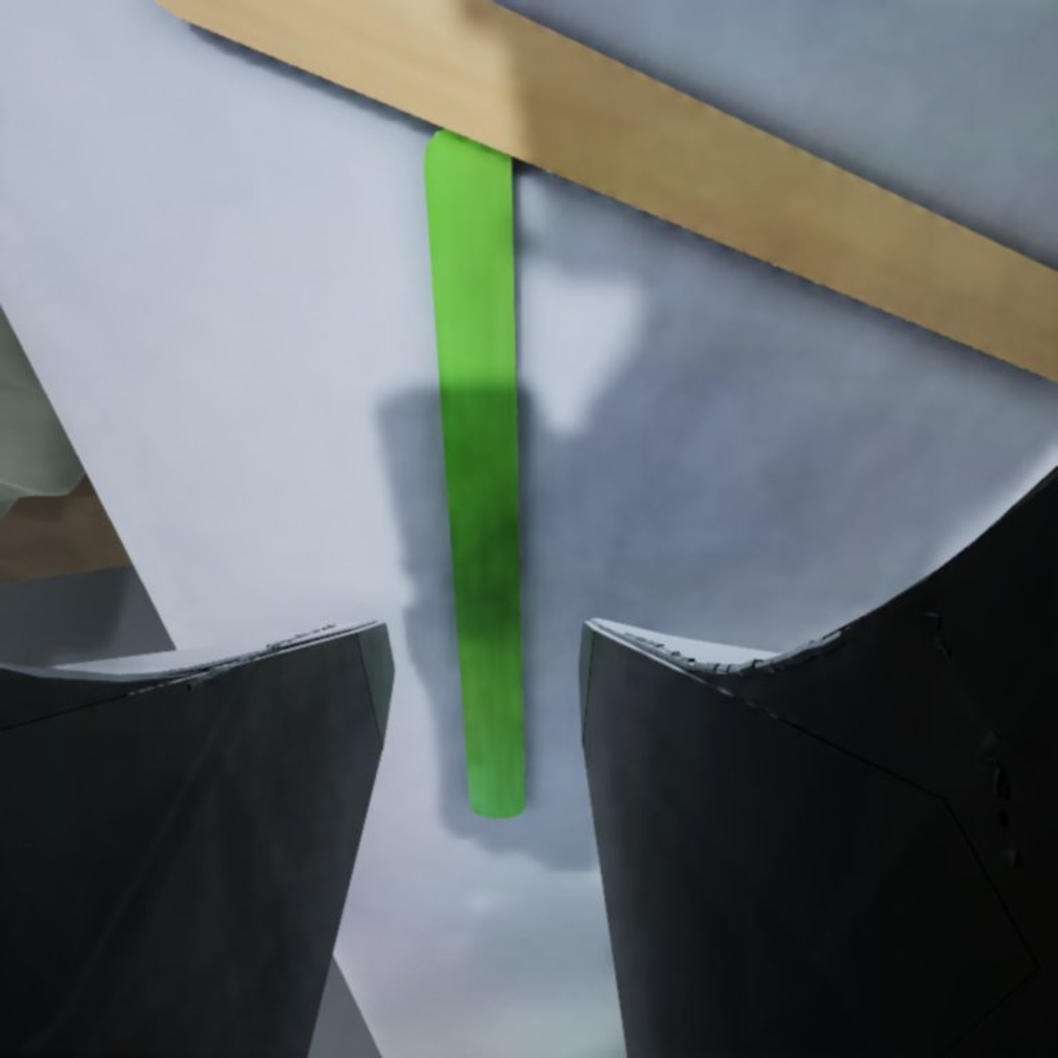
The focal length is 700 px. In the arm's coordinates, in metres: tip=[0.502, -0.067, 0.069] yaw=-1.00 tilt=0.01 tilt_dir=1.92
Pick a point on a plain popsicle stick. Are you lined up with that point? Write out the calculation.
Plain popsicle stick: at (858, 250)
Where the gripper would land: (484, 578)
Error right in the image ≈ 0.045 m
Error up in the image ≈ 0.051 m
Image right, in the arm's axes = (cos(yaw), sin(yaw)) = (cos(-1.00), sin(-1.00)) = (0.540, -0.841)
Image up, in the arm's axes = (-sin(yaw), cos(yaw)) = (0.841, 0.540)
Move = error right × image right + error up × image up = 0.045 × (0.540, -0.841) + 0.051 × (0.841, 0.540) = (0.067, -0.010) m
Target = tip + move = (0.502, -0.067) + (0.067, -0.010) = (0.569, -0.077) m
Length of the move = √(0.067² + (-0.010)²) = 0.068 m
Lined up (within 0.02 m)? 0.068 ≥ 0.02, so no
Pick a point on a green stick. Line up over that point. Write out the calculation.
Green stick: at (474, 237)
Where the gripper would land: (484, 578)
Error right in the image ≈ 0.001 m
Error up in the image ≈ 0.053 m
Image right, in the arm's axes = (cos(yaw), sin(yaw)) = (cos(-1.00), sin(-1.00)) = (0.540, -0.841)
Image up, in the arm's axes = (-sin(yaw), cos(yaw)) = (0.841, 0.540)
Move = error right × image right + error up × image up = 0.001 × (0.540, -0.841) + 0.053 × (0.841, 0.540) = (0.045, 0.028) m
Target = tip + move = (0.502, -0.067) + (0.045, 0.028) = (0.547, -0.039) m
Length of the move = √(0.045² + 0.028²) = 0.053 m
Lined up to begin with (within 0.02 m)? 0.053 ≥ 0.02, so no
